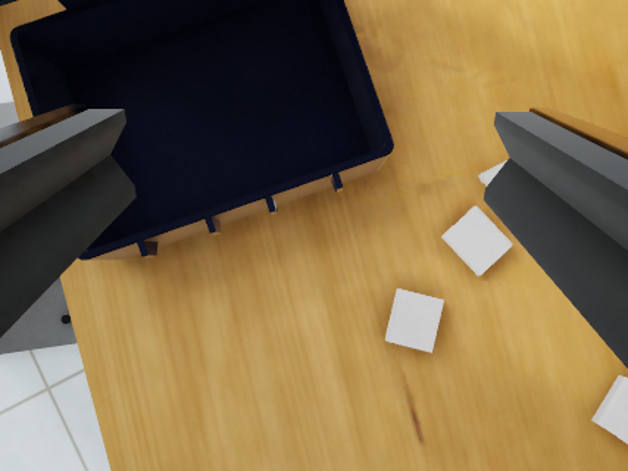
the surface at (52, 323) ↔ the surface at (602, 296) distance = 100.0 cm
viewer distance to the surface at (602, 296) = 7.3 cm
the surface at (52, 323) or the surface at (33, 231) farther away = the surface at (52, 323)
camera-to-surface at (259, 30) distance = 22.9 cm
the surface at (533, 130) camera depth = 9.7 cm
